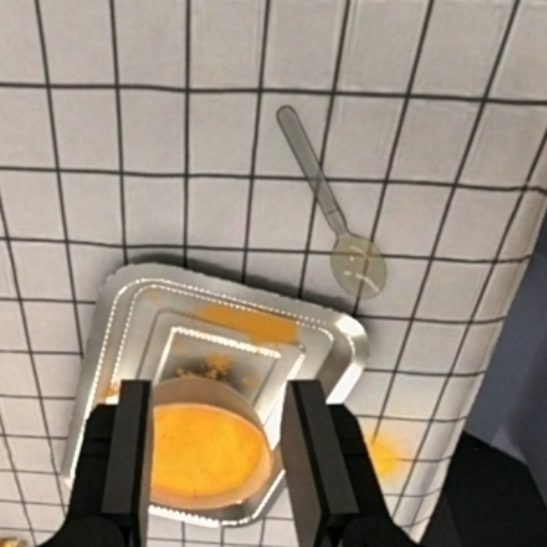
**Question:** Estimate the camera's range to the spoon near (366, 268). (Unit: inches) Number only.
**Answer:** 15.4

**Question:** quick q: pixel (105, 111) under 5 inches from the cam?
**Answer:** Nope

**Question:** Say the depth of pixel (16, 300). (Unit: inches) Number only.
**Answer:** 15.4

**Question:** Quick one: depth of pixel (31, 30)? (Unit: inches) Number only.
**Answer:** 12.0

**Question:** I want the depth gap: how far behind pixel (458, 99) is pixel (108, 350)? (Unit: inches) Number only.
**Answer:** 2.4

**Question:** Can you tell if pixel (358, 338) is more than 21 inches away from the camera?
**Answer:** Nope

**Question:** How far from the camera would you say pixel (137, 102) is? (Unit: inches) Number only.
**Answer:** 12.9

